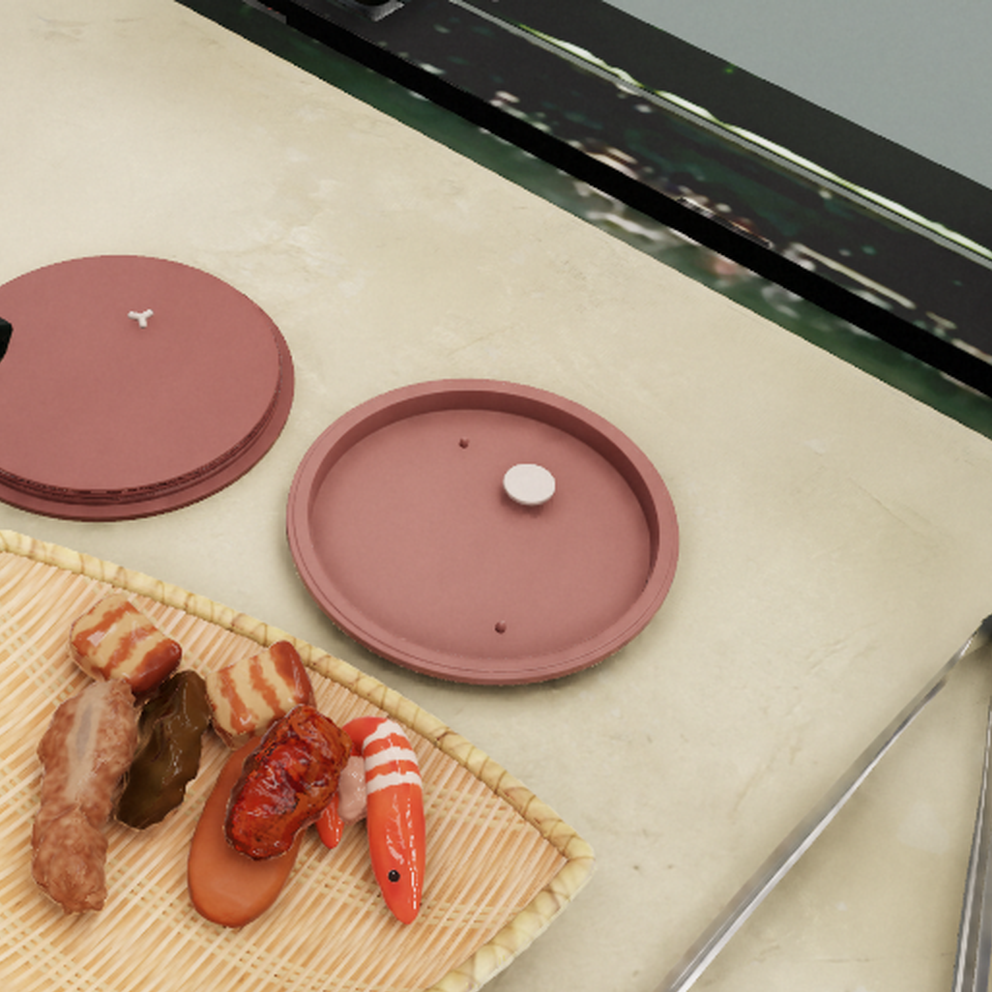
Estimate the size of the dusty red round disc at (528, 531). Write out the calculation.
Physical span ≈ 14.3 cm
Edge pixels: (286, 531), (678, 531)
Span in pixels = 678 - 286 = 392 px
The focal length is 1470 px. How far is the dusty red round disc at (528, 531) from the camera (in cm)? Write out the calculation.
Depth = focal length × physical span / span in pixels = 1470 × 14.3 / 392 = 53.6 cm
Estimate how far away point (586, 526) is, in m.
0.55
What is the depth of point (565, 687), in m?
0.51
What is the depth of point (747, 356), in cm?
61.7
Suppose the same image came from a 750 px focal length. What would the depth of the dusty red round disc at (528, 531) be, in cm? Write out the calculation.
Depth = focal length × physical span / span in pixels = 750 × 14.3 / 392 = 27.4 cm
